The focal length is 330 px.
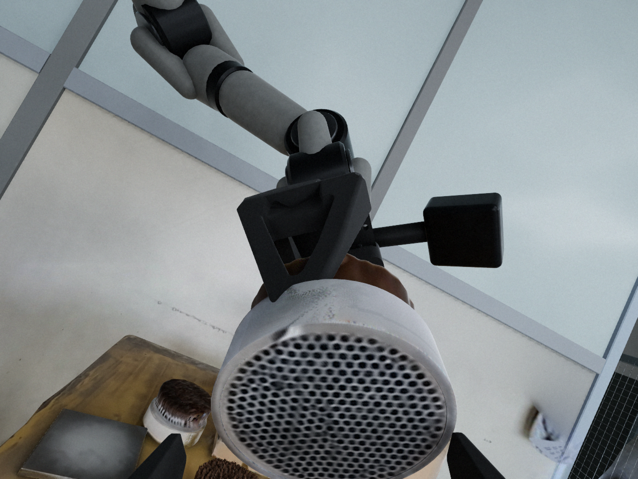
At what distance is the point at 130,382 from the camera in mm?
522

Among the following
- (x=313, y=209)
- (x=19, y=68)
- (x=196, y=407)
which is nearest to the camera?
(x=313, y=209)

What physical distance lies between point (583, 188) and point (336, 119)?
1.27m

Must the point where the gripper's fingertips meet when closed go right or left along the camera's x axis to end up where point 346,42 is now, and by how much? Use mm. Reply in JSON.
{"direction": "right", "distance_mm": 84}

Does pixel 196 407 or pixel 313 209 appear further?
pixel 196 407

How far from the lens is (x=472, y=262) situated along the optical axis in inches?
7.86

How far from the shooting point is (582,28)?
1.16 metres

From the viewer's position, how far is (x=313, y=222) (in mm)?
161

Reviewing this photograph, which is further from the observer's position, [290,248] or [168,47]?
[168,47]

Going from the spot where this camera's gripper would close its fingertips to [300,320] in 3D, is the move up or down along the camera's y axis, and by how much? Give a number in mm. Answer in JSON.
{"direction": "up", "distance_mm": 45}

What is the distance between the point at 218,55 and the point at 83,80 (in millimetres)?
692

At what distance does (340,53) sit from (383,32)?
159 millimetres

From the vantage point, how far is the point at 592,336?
1.19 metres

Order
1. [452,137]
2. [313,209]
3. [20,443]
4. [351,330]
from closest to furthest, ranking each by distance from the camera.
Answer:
1. [351,330]
2. [313,209]
3. [20,443]
4. [452,137]

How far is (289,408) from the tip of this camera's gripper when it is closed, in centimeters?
1.4

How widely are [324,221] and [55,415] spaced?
1.483 ft

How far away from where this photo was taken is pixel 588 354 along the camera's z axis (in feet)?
3.85

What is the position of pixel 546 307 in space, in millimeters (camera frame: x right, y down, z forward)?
(800, 238, 1155)

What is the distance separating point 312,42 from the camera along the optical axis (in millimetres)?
981

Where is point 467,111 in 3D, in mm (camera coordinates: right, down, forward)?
(491, -425, 1085)

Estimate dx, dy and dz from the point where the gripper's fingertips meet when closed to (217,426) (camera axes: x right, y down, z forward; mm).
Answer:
(-36, -2, 7)

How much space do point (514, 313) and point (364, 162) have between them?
1.09m

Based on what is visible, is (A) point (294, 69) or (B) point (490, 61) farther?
(B) point (490, 61)

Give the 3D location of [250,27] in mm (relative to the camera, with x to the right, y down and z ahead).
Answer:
(-196, -610, 944)

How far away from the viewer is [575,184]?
1.17m

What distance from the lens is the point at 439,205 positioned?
19.8 centimetres

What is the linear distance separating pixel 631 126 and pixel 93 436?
1757 millimetres
